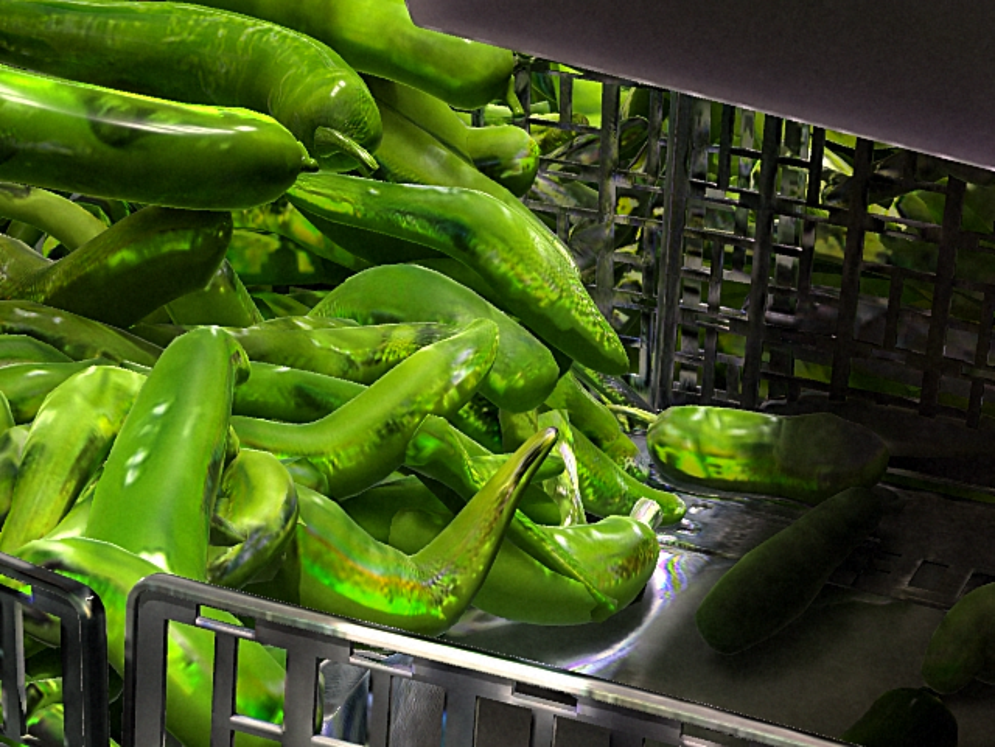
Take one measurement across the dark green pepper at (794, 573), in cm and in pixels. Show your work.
Actual size ~ 3.1 cm
Opposite edges: (769, 538), (812, 599)
Apparent size = sqrt((812 - 769)**2 + (599 - 538)**2) = 75 px
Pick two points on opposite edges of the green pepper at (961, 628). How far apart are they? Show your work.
Actual size ~ 4.3 cm
Opposite edges: (944, 693), (972, 591)
Apparent size = sqrt((972 - 944)**2 + (693 - 591)**2) = 106 px
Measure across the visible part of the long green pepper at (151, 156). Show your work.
Actual size ~ 3.8 cm
Opposite edges: (143, 203), (162, 99)
Apparent size = sqrt((162 - 143)**2 + (203 - 99)**2) = 106 px
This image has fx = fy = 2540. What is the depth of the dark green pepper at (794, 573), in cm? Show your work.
Depth = focal length * actual size / apparent size = 2540 * 3.1 / 75 = 105.0 cm
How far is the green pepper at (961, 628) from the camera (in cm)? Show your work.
Depth = focal length * actual size / apparent size = 2540 * 4.3 / 106 = 103.0 cm
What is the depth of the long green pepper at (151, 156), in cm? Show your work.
Depth = focal length * actual size / apparent size = 2540 * 3.8 / 106 = 91.1 cm
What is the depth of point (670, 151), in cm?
116.9
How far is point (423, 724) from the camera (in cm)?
76.3
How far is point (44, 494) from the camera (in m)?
0.84
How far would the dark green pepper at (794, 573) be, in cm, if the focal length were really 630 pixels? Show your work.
Depth = focal length * actual size / apparent size = 630 * 3.1 / 75 = 26.0 cm
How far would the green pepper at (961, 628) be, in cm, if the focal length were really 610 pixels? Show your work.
Depth = focal length * actual size / apparent size = 610 * 4.3 / 106 = 24.7 cm
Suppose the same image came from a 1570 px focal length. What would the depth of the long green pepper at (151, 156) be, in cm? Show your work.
Depth = focal length * actual size / apparent size = 1570 * 3.8 / 106 = 56.3 cm
